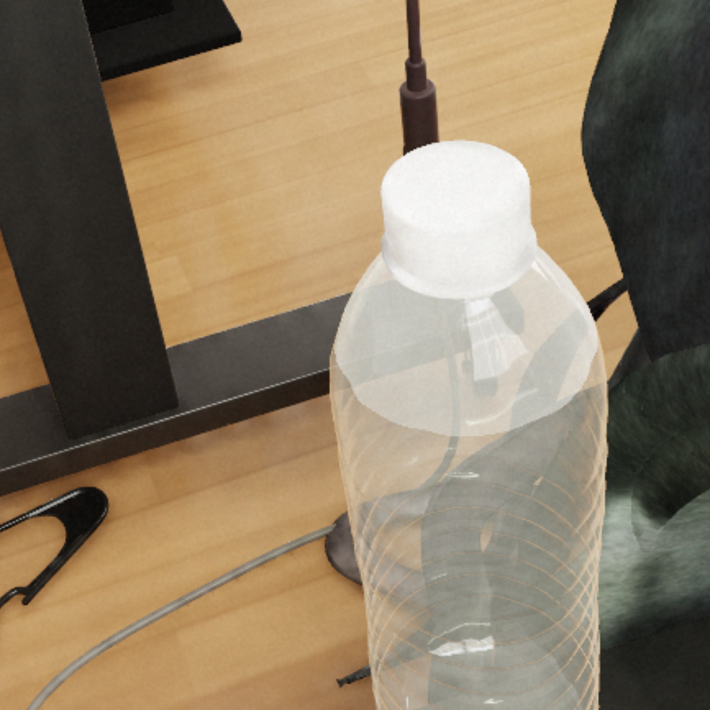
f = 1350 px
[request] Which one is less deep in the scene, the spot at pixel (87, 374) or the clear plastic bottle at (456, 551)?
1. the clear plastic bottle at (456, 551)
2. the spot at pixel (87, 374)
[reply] 1. the clear plastic bottle at (456, 551)
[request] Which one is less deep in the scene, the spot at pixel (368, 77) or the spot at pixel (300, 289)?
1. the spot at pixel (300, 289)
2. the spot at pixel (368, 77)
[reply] 1. the spot at pixel (300, 289)
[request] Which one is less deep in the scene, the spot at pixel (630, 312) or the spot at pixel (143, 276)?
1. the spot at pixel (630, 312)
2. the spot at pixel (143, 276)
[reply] 2. the spot at pixel (143, 276)
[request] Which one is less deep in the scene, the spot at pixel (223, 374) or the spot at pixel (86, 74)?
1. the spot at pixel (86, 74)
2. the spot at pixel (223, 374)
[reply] 1. the spot at pixel (86, 74)
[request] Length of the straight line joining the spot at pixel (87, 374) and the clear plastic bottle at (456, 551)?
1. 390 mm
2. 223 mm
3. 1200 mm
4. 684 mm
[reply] 4. 684 mm
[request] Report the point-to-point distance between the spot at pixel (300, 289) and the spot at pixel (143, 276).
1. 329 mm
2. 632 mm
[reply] 1. 329 mm
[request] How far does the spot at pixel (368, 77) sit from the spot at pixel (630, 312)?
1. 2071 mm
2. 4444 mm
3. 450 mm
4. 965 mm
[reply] 3. 450 mm
